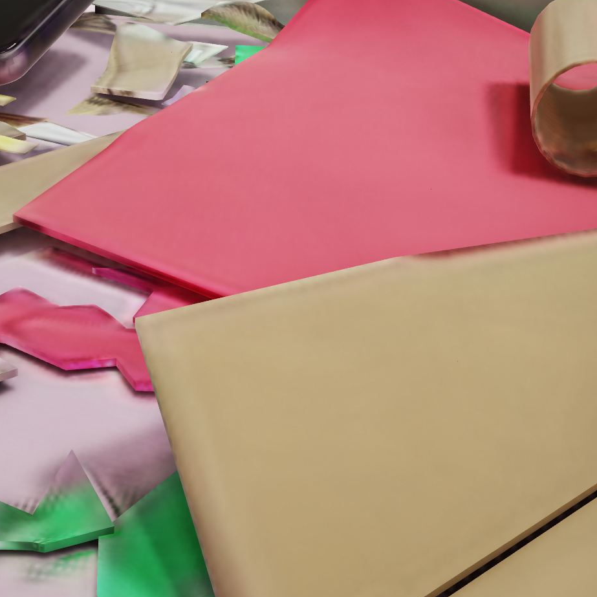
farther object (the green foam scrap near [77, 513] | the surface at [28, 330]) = surface at [28, 330]
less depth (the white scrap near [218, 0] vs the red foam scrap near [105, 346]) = red foam scrap
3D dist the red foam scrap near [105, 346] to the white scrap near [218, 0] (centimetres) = 21.3
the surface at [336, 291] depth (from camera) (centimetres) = 22.1
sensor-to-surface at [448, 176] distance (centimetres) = 31.9
